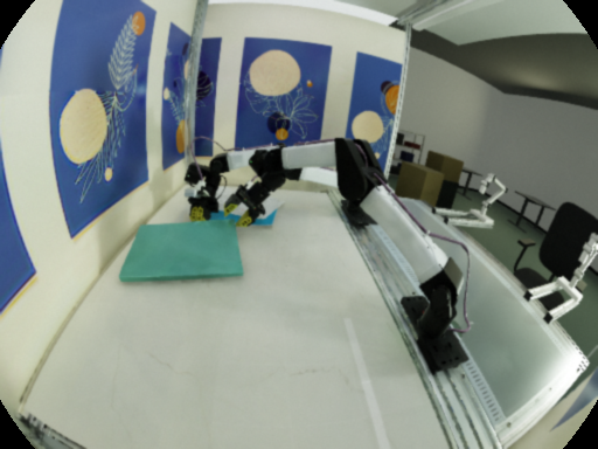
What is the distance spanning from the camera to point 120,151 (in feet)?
1.722

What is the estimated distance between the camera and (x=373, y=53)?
3.050 feet

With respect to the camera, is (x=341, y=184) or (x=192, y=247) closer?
(x=341, y=184)

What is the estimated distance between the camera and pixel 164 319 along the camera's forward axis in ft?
1.292

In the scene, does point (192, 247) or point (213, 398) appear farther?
point (192, 247)

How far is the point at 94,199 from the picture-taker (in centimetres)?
43.2

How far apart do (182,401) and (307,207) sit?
2.707ft

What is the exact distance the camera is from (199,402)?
266 millimetres

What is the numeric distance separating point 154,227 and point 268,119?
2.372ft

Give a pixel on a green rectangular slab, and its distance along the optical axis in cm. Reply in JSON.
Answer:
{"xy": [162, 261], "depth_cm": 51.7}

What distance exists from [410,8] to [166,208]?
4.558 ft

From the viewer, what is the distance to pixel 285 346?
391mm

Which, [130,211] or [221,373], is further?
[130,211]

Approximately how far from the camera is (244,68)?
0.930 metres

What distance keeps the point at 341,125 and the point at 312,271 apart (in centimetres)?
80.5

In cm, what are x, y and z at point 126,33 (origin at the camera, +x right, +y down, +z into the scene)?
(-46.8, -51.9, 37.6)

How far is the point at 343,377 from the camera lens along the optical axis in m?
0.342

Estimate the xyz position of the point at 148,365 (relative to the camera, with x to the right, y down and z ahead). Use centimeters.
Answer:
(-25.3, 23.8, 29.8)
